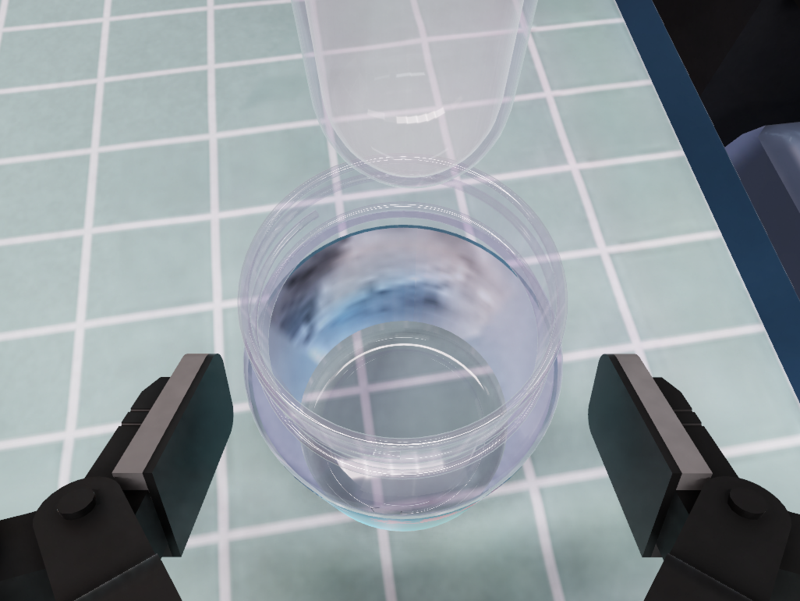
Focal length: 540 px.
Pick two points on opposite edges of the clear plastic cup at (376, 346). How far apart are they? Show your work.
Actual size ≈ 4.7 cm
Opposite edges: (243, 342), (562, 353)
Size in the image = √((562 - 243)² + (353 - 342)²) = 319 px
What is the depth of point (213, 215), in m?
0.211
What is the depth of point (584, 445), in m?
0.175
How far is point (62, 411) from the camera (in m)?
0.180
